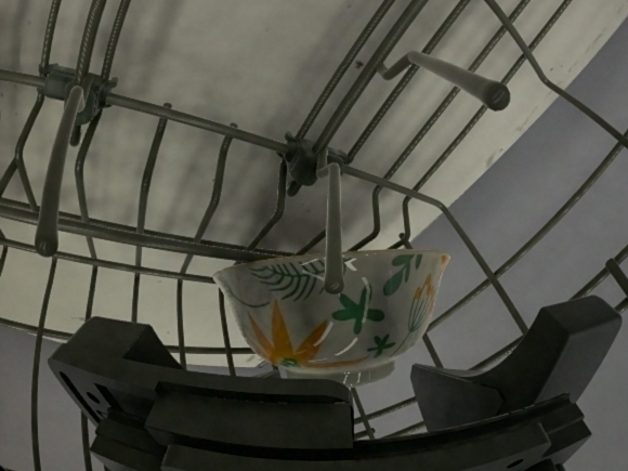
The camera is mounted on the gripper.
**Tell me the distance between the camera and the surface at (535, 135). Measure in centimetres. Round it. Say it as you would aloud.**
twenty-four centimetres

**The surface at (249, 216) is the target. How far do I shift sideways and vertically to align (centimetres)? Round it. Say it as you would aloud.**
six centimetres left, six centimetres up

**In the end effector frame, what up/down move lines me up with the surface at (535, 135) (centimetres)? Round it. Say it as you would aloud.**
twelve centimetres up

**Robot self-check: advance 20 centimetres in gripper direction; still short of the surface at (249, 216)?**
no

**In this image, is the surface at (326, 142) less than 20 centimetres from the tips of the fingers?**
yes

**am i left of the surface at (535, 135)**
yes

